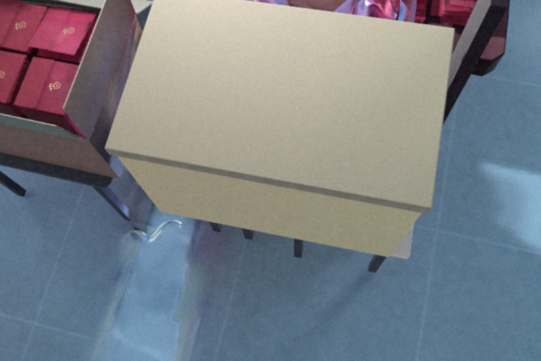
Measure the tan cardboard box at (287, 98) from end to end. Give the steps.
Physical size ≈ 60.4 cm
Opposite edges: (128, 76), (443, 121)
Size in the image = √((443 - 128)² + (121 - 76)²) = 318 px
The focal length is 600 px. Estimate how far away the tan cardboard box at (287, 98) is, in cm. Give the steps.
Depth = focal length × physical size / size in the image = 600 × 60.4 / 318 = 114.0 cm
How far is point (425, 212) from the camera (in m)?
1.071
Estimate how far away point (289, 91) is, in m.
1.144
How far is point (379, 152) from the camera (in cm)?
109.0
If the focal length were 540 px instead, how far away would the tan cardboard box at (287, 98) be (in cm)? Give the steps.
Depth = focal length × physical size / size in the image = 540 × 60.4 / 318 = 102.6 cm
